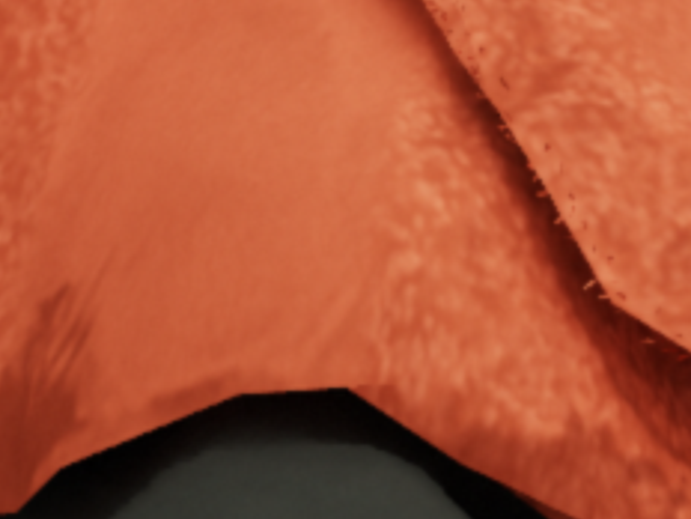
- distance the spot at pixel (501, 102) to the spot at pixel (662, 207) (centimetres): 2.3
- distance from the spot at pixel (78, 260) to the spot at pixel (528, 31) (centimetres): 6.2
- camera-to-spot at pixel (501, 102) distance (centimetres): 27.8
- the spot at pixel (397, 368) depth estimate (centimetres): 26.7
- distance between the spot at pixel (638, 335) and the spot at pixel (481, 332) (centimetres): 2.2
